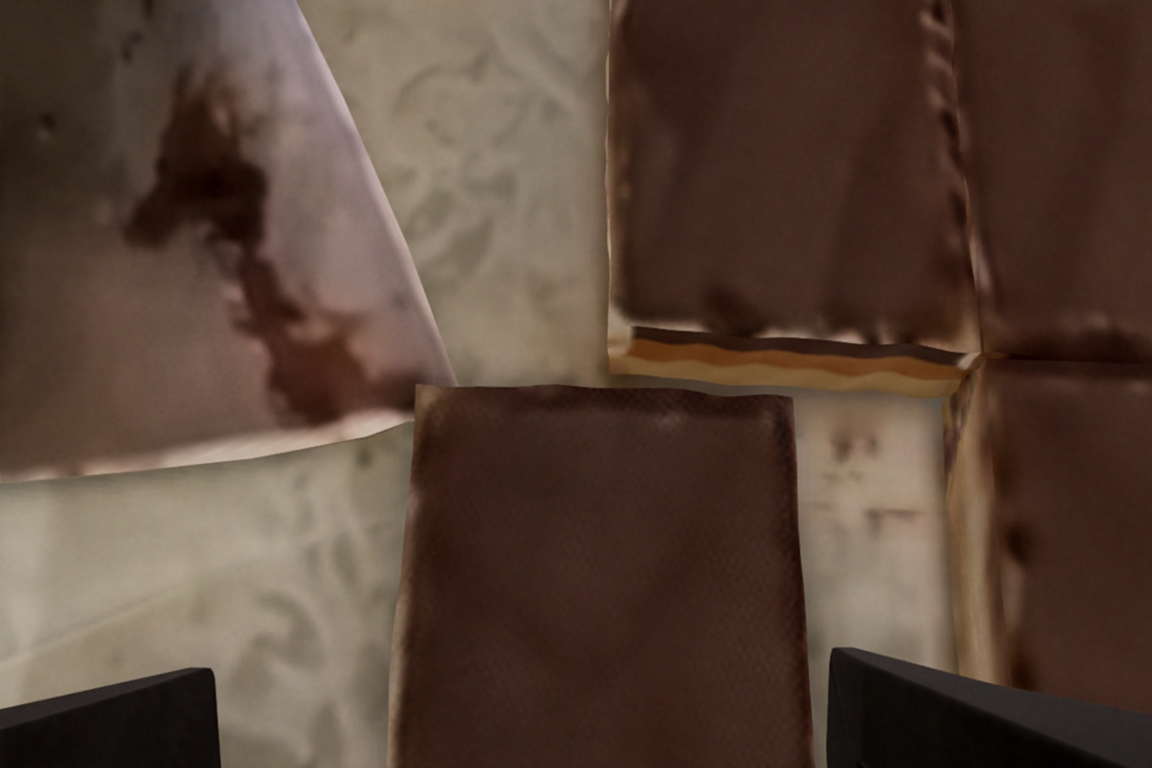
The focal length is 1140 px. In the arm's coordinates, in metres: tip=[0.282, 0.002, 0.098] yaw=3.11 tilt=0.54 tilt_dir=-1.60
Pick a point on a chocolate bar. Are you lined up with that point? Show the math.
Chocolate bar: at (767, 50)
Spot straight below the gripper: (533, 719)
Offset right in the picture ≈ 0.035 m
Offset up in the picture ≈ 0.102 m
Picture right, in the arm's axes = (cos(yaw), sin(yaw)) = (cos(3.11), sin(3.11)) = (-1.000, 0.032)
Picture up, in the arm's axes = (-sin(yaw), cos(yaw)) = (-0.032, -1.000)
Move = offset right * picture right + offset up * picture up = 0.035 * (-1.000, 0.032) + 0.102 * (-0.032, -1.000) = (-0.038, -0.101) m
Target = tip + move = (0.282, 0.002) + (-0.038, -0.101) = (0.244, -0.099) m
Distance to move = sqrt((-0.038)^2 + (-0.101)^2) = 0.108 m
Lined up (within 0.02 m)? 0.108 >= 0.02, so no
